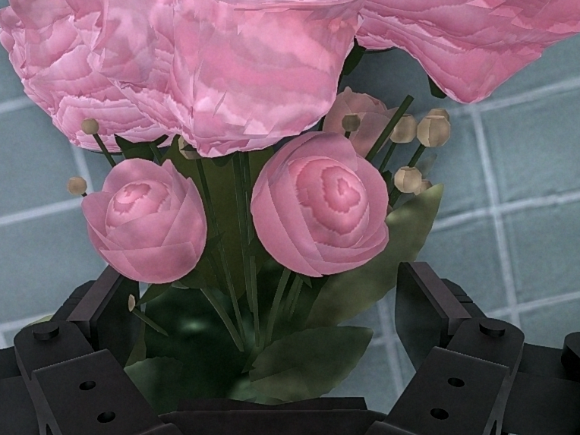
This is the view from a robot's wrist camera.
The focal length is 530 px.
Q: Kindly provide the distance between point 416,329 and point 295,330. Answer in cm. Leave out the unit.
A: 4.3
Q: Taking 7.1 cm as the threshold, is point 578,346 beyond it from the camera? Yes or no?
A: Yes.
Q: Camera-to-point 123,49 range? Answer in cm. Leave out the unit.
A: 9.0
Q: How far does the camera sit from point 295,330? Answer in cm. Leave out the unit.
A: 16.5
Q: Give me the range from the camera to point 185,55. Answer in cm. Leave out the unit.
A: 8.1
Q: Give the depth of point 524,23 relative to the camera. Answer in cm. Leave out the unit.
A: 9.4
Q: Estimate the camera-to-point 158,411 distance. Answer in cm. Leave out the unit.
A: 14.6
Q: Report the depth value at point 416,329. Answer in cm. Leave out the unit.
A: 13.5
